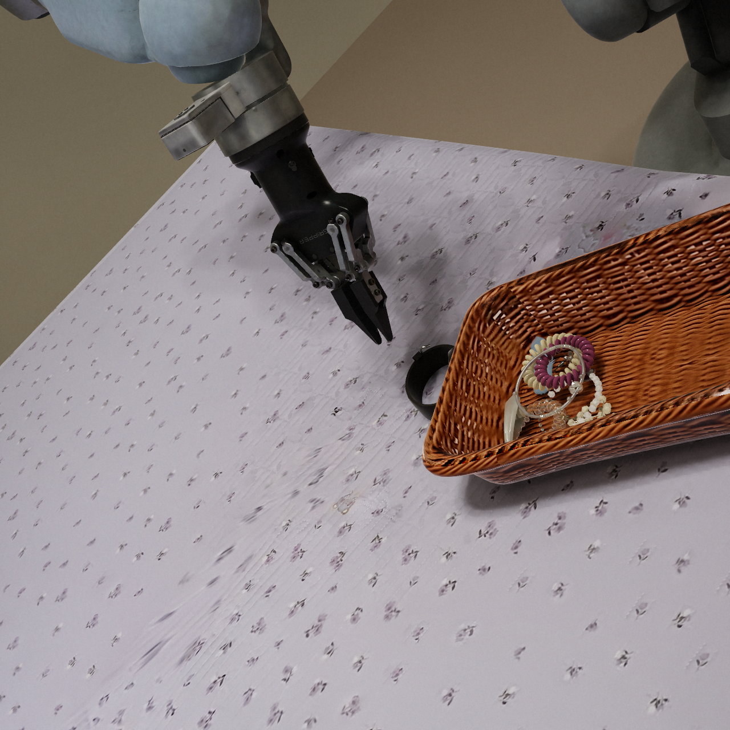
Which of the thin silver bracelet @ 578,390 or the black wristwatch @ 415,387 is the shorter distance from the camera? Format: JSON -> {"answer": "thin silver bracelet"}
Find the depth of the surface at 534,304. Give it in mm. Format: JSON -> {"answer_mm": 1087}
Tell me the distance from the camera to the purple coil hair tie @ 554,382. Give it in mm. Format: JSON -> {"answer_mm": 1015}
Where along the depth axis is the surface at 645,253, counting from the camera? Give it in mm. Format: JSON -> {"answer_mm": 1015}
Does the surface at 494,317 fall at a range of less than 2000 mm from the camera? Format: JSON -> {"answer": true}
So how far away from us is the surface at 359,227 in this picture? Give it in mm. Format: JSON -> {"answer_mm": 1071}
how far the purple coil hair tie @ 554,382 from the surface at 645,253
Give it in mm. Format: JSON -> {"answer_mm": 120}
